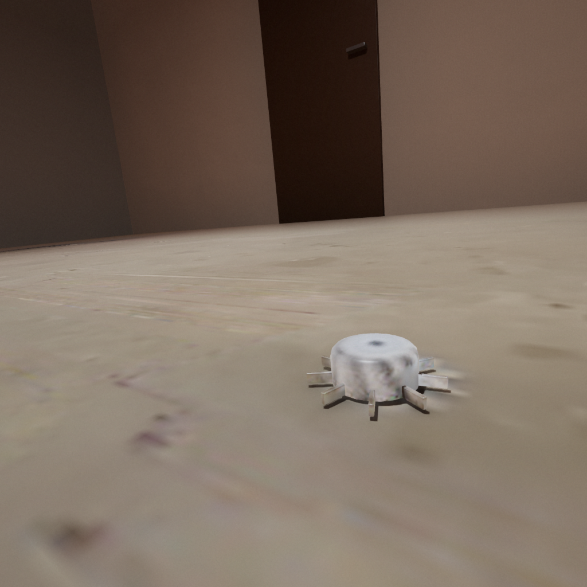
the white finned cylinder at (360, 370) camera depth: 14.0cm
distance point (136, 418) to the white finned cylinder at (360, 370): 9.2cm
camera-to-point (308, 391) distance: 15.7cm
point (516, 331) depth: 20.2cm
